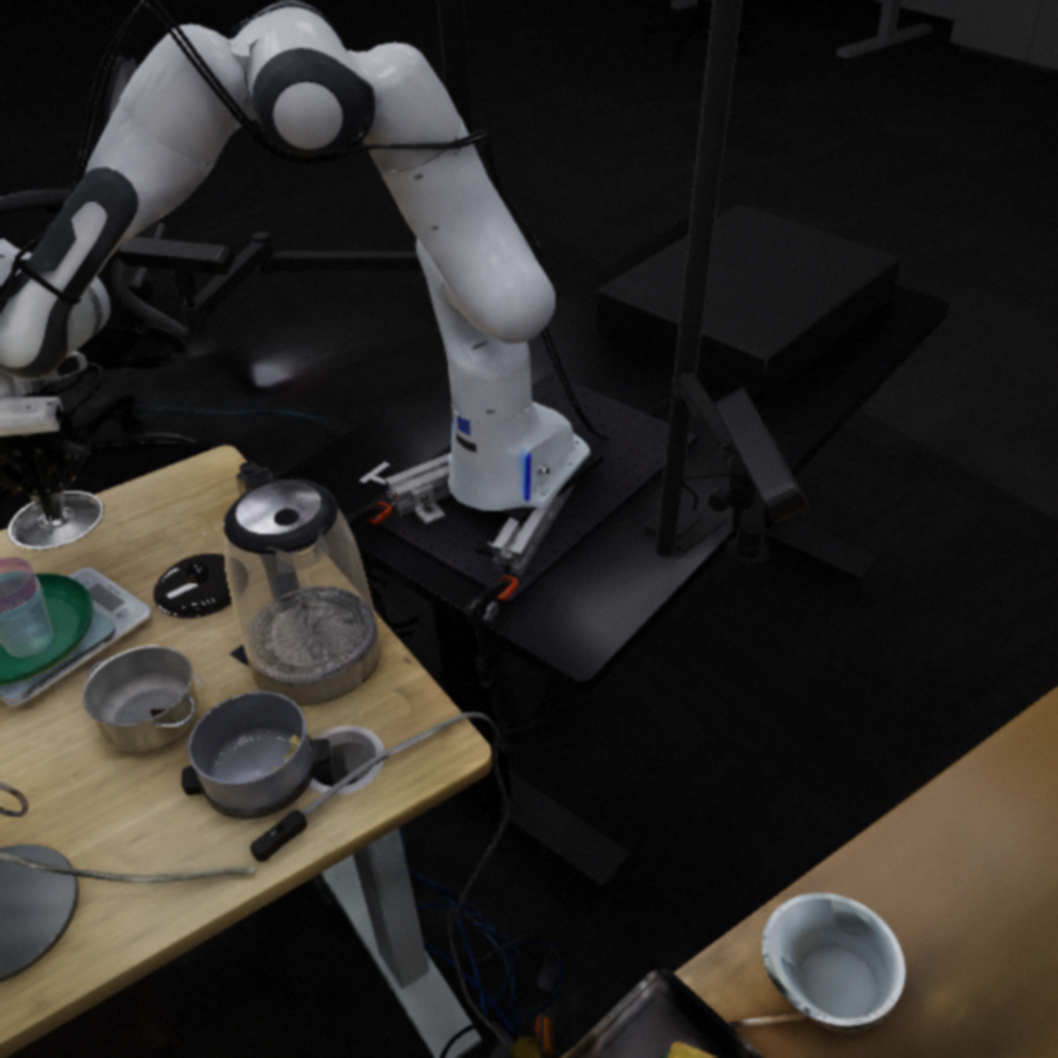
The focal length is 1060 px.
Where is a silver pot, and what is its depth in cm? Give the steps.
Position in the image: (124, 685)
Edges: (90, 715), (194, 681)
Span in pixels = sqrt((194 - 90)**2 + (715 - 681)**2) = 109 px
True span ~ 12.7 cm
Distance from the camera = focal length * true span / span in pixels = 1060 * 12.7 / 109 = 123.5 cm
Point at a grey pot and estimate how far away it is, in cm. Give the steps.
Position in the image: (223, 757)
Edges: (206, 800), (299, 707)
Span in pixels = sqrt((299 - 206)**2 + (800 - 707)**2) = 132 px
True span ~ 13.4 cm
Distance from the camera = focal length * true span / span in pixels = 1060 * 13.4 / 132 = 107.6 cm
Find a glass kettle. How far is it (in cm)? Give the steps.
Position in the image: (321, 630)
Edges: (268, 469), (327, 702)
Span in pixels = sqrt((327 - 268)**2 + (702 - 469)**2) = 240 px
True span ~ 27.5 cm
Distance from the camera = focal length * true span / span in pixels = 1060 * 27.5 / 240 = 121.5 cm
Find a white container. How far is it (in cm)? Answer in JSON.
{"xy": [824, 933], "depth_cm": 105.2}
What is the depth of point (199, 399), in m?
3.222
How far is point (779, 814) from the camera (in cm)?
200.7
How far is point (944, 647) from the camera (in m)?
2.312
